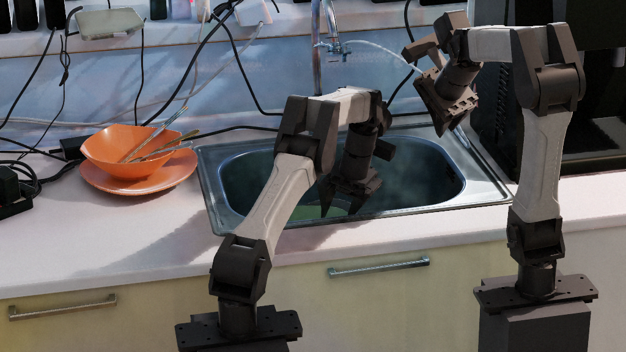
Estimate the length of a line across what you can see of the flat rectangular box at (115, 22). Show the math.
True size ~ 13.4 cm
Edge pixels: (77, 27), (142, 20)
Size in the image = sqrt((142 - 77)**2 + (27 - 20)**2) = 65 px
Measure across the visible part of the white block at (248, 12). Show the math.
True size ~ 7.0 cm
Edge pixels: (234, 14), (268, 11)
Size in the image = sqrt((268 - 234)**2 + (14 - 11)**2) = 34 px
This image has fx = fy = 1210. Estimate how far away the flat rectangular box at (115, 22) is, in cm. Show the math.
Distance = focal length * true size / size in the image = 1210 * 13.4 / 65 = 249.4 cm
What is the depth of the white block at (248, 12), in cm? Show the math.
Distance = focal length * true size / size in the image = 1210 * 7.0 / 34 = 249.1 cm
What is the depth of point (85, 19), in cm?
255.2
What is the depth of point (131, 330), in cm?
217.9
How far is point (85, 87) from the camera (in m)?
2.591
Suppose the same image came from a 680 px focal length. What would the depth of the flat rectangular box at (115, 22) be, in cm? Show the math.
Distance = focal length * true size / size in the image = 680 * 13.4 / 65 = 140.2 cm
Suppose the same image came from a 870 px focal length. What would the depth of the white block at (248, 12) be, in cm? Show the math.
Distance = focal length * true size / size in the image = 870 * 7.0 / 34 = 179.1 cm
